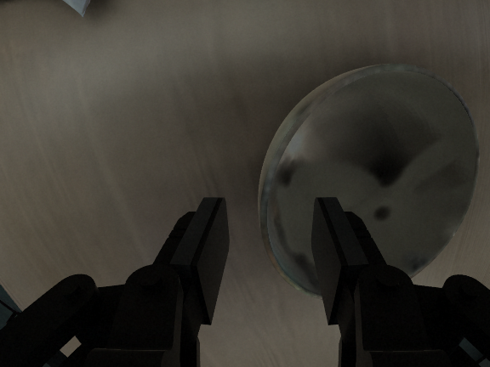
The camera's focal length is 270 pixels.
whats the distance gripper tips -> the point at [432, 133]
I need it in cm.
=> 10.9 cm
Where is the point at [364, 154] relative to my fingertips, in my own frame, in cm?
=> right: 5.7 cm, up: 0.4 cm, forward: 7.6 cm
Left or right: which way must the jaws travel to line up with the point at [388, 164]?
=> right
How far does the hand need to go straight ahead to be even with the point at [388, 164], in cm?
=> 7.6 cm
